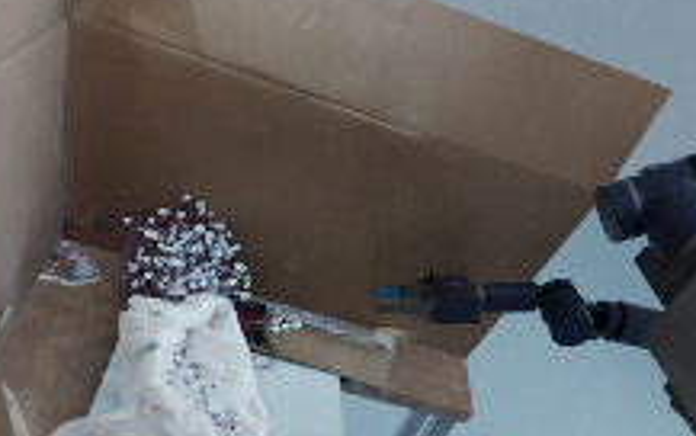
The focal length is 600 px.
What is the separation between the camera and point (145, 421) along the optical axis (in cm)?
72.2

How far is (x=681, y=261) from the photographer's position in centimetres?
77.8

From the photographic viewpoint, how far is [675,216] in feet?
2.892

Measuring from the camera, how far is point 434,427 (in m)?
1.235

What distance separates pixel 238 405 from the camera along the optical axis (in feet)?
2.841

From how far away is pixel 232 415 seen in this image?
0.864m

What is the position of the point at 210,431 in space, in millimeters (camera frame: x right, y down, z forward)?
(-186, 286, 748)

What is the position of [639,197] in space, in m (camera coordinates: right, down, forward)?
(0.411, -0.014, 0.965)

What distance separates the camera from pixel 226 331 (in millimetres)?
938

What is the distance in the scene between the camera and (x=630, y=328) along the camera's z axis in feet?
3.491

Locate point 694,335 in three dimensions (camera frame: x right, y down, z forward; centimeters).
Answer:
(37.8, 14.1, 72.0)

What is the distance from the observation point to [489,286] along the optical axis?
1.091 metres
